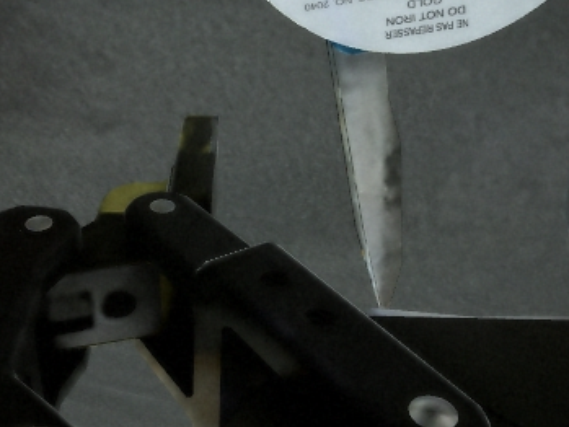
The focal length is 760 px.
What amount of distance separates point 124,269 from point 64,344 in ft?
0.05

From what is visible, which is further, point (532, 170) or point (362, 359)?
point (532, 170)

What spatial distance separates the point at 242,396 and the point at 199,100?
0.844 ft

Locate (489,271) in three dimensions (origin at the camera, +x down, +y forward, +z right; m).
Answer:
(0.034, 0.454, 0.118)

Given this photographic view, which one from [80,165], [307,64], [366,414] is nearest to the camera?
[366,414]

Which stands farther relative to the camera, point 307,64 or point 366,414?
point 307,64

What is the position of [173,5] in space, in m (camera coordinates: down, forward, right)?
(-0.086, 0.312, -0.046)

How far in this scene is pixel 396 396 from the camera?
79 millimetres

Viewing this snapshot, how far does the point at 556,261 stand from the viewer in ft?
1.47

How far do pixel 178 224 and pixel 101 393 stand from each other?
490 mm

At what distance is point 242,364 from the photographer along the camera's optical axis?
0.10 meters

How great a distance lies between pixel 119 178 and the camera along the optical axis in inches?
15.32

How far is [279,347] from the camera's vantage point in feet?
0.28

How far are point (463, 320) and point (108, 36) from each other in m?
0.26

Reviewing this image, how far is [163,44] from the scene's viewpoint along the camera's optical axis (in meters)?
0.33

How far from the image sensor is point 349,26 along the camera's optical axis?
0.629ft

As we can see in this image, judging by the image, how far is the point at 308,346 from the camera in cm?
8.4

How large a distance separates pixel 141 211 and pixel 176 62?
0.23m

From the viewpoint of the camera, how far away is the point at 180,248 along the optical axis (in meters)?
0.11

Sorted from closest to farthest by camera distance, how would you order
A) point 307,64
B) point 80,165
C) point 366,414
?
point 366,414 → point 307,64 → point 80,165

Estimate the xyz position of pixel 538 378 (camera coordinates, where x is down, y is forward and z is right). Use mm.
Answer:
(19, 92, 30)

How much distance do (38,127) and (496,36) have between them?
0.21m
